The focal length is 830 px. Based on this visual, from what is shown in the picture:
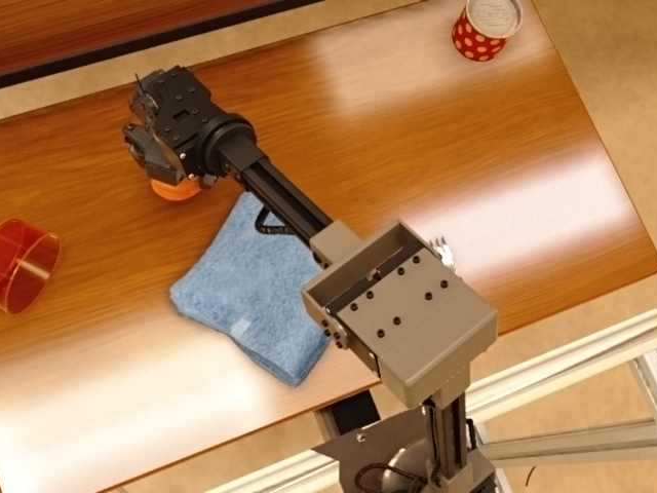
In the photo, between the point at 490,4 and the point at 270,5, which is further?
the point at 490,4

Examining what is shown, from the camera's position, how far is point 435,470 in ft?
1.976

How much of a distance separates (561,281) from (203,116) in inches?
18.61

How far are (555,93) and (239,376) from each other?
484mm

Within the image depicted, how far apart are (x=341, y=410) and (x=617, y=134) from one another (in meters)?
1.102

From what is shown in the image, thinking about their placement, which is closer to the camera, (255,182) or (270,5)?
(255,182)

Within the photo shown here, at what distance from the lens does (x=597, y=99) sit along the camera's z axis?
67.83 inches

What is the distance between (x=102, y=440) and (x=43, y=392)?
0.071m

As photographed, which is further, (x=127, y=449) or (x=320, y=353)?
(x=320, y=353)

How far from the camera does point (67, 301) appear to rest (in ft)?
2.625

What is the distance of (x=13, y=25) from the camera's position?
2.478 ft

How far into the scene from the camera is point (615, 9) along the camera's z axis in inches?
70.59

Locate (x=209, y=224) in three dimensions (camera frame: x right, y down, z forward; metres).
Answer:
(-0.121, -0.023, 0.846)

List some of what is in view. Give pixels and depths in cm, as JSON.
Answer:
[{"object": "transparent cup", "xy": [20, 254], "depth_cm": 72.3}]

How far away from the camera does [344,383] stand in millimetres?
824

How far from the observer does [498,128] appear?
93.2 centimetres

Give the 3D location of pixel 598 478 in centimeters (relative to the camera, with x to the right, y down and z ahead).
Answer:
(48.6, 41.6, 150.1)

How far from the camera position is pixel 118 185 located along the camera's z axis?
841 mm
